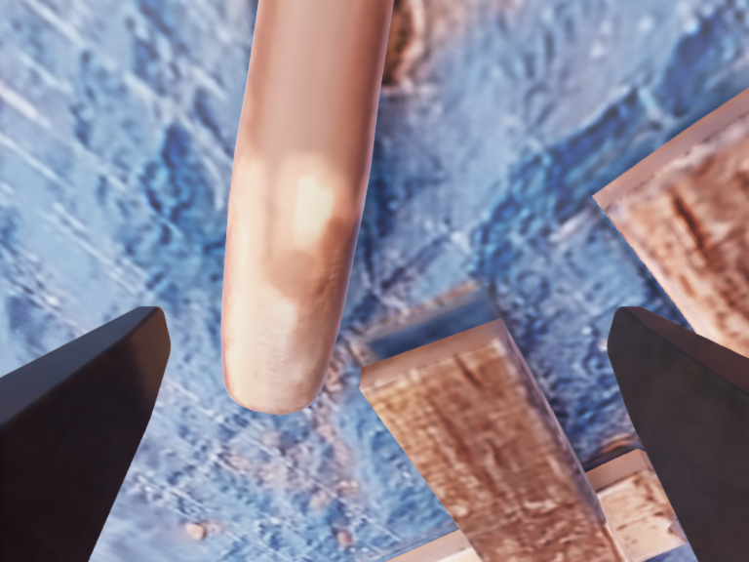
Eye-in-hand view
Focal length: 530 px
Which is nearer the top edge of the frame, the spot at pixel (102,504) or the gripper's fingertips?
the gripper's fingertips

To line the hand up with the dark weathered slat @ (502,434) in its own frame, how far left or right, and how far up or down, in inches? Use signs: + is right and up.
[1.5, -2.6]

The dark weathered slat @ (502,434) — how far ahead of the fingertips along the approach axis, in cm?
3.8

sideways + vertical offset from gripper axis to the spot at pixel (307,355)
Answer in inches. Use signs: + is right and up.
[-0.8, -1.1]

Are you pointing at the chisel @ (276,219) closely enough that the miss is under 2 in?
yes

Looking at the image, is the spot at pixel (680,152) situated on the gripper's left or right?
right

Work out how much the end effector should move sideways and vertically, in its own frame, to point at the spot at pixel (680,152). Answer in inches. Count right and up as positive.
[2.9, 0.9]

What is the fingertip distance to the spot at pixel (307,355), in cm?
4.4

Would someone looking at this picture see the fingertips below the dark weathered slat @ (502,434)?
no

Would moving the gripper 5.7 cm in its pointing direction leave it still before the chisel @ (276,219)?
no

